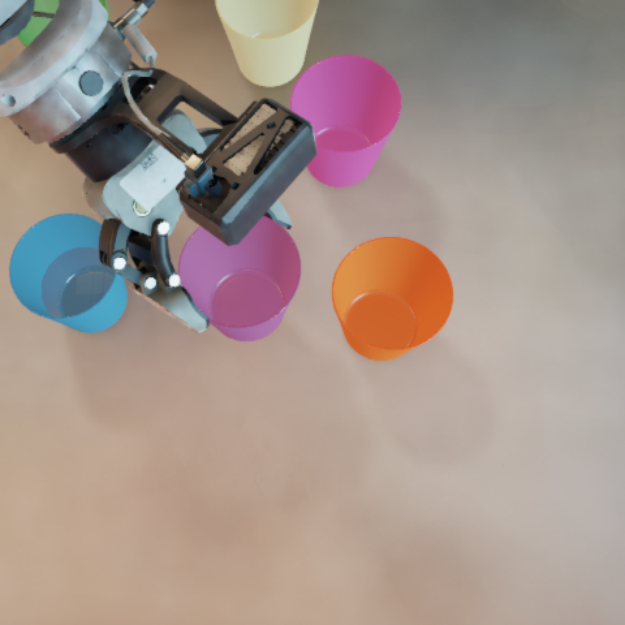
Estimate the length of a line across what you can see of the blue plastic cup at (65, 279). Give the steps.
Physical span ≈ 9.4 cm
Edges: (41, 220), (88, 333)
Apparent span = √((88 − 41)² + (333 − 220)²) = 122 px
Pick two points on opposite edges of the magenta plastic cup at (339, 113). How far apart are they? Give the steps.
Physical span ≈ 9.2 cm
Edges: (309, 170), (369, 59)
Apparent span = √((369 − 309)² + (170 − 59)²) = 126 px
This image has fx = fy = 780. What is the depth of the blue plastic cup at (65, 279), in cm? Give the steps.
Depth = focal length × physical span / apparent span = 780 × 9.4 / 122 = 60.1 cm
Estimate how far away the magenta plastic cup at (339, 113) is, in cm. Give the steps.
Depth = focal length × physical span / apparent span = 780 × 9.2 / 126 = 57.0 cm
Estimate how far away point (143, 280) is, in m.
0.47
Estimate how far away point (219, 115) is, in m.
0.38
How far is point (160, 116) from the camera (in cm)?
39.1
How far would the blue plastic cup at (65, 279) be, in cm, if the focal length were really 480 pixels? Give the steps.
Depth = focal length × physical span / apparent span = 480 × 9.4 / 122 = 37.0 cm
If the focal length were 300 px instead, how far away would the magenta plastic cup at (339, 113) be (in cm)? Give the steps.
Depth = focal length × physical span / apparent span = 300 × 9.2 / 126 = 21.9 cm
